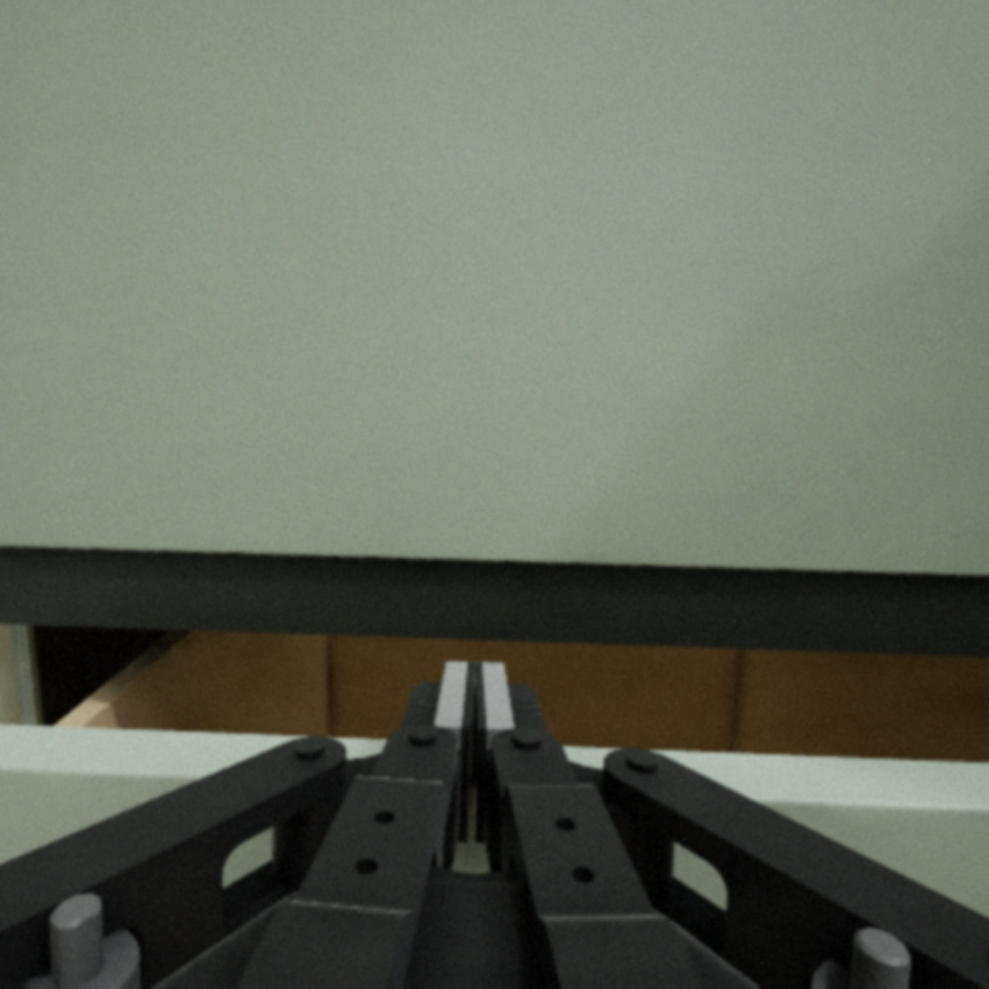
Side of the spot at <907, 13> with respect to the end effector: left or right? -> right
For the hand to aim right at the spot at <907, 13>, up or down according to its camera? -> up
How far should the fingers shift up or down, in the wrist frame, to be in line with the spot at <139, 594>? -> 0.8 cm up
